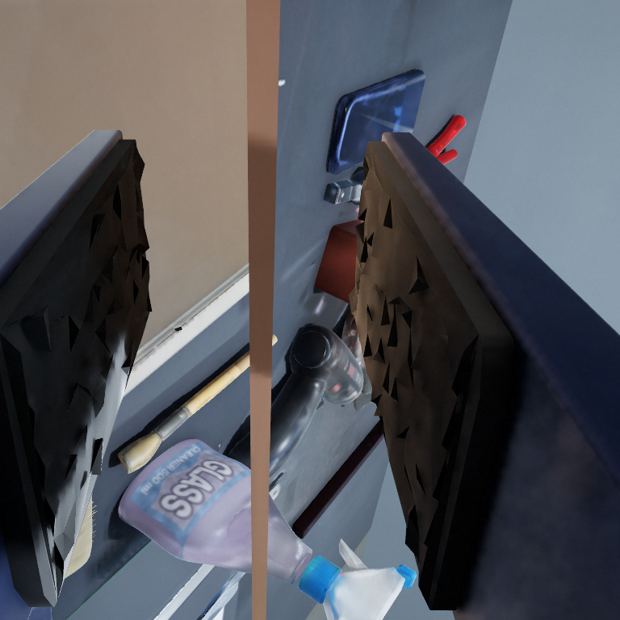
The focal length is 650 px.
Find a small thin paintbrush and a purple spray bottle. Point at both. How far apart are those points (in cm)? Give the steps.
Small thin paintbrush: at (136, 459), depth ≈ 46.7 cm
Purple spray bottle: at (187, 483), depth ≈ 50.6 cm
Offset in the image plane ≈ 4.2 cm
Depth offset = 50.6 - 46.7 = 3.9 cm
Straight-line distance = √(offset in the image plane² + depth offset²) = √(4.2² + 3.9²) = 5.7 cm
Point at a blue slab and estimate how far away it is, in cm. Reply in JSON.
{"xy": [403, 95], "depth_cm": 59.7}
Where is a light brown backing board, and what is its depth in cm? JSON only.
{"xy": [261, 102], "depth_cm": 5.3}
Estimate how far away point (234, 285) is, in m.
0.48
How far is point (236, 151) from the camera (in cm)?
42.3
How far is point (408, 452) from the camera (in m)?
0.06
